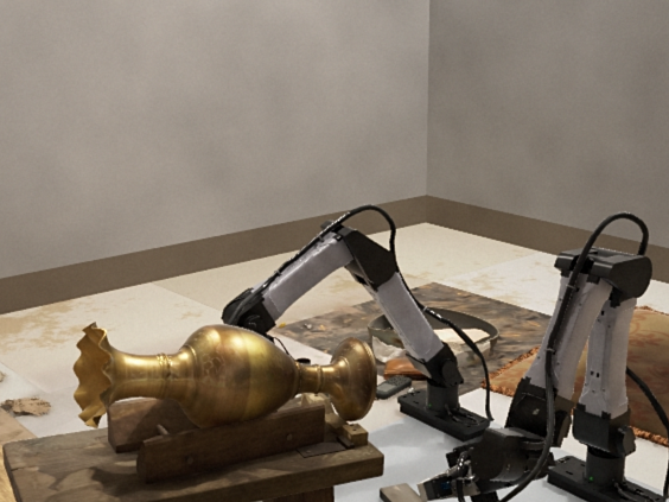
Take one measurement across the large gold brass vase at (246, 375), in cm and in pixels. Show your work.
True size ≈ 39.8 cm
Edges: (75, 375), (376, 375)
Size in pixels = 376 − 75 = 301 px
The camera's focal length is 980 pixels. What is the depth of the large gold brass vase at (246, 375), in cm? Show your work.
Distance = focal length × true size / size in pixels = 980 × 39.8 / 301 = 129.6 cm
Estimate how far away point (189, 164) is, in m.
2.861
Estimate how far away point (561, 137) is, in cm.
291.3
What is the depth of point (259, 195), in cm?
303.4
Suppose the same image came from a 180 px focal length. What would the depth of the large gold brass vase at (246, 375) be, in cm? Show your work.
Distance = focal length × true size / size in pixels = 180 × 39.8 / 301 = 23.8 cm
